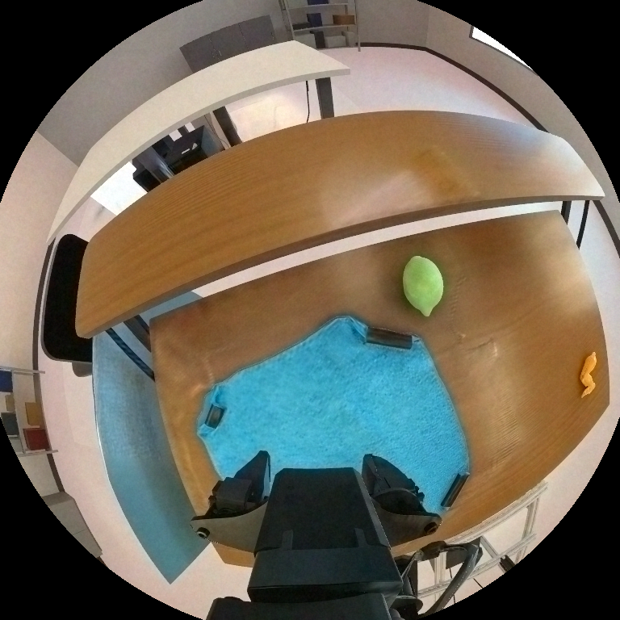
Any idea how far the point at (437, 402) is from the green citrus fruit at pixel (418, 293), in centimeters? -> 12.2
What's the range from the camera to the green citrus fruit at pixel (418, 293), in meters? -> 0.201
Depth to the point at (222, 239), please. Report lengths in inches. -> 5.5
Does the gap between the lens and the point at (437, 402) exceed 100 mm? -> Yes
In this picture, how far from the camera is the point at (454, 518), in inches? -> 6.3
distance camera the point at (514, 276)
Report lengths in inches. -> 8.6
